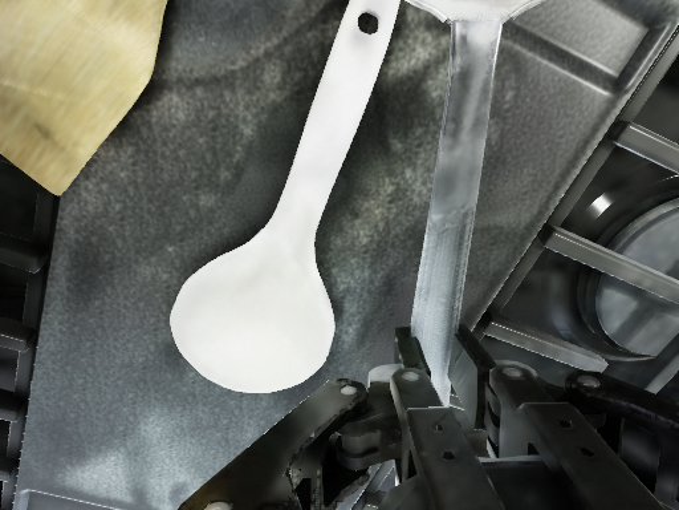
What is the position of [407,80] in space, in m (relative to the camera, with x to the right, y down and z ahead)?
(0.030, -0.078, 0.191)

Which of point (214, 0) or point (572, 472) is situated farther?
point (214, 0)

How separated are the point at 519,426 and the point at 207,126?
17.3cm

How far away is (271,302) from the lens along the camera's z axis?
23.4cm

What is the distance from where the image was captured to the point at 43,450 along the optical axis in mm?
286

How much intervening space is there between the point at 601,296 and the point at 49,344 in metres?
0.34

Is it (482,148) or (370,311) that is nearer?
(482,148)

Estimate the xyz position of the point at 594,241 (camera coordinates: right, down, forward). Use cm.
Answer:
(16.4, -0.9, 27.5)

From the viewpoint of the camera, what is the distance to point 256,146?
0.661 feet

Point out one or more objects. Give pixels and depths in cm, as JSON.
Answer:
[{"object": "white serving spoon", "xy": [232, 319], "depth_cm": 23.0}, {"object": "silver ladle", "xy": [484, 16], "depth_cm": 9.8}]

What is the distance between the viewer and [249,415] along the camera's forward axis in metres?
0.28

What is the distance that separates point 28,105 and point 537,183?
23.5cm

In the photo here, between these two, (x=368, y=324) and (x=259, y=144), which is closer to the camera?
(x=259, y=144)

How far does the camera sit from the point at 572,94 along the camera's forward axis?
195 mm

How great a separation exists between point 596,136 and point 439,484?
0.19 meters

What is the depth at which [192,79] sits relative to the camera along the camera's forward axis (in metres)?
0.19

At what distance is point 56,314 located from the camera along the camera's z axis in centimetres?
23.9

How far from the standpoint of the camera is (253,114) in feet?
0.64
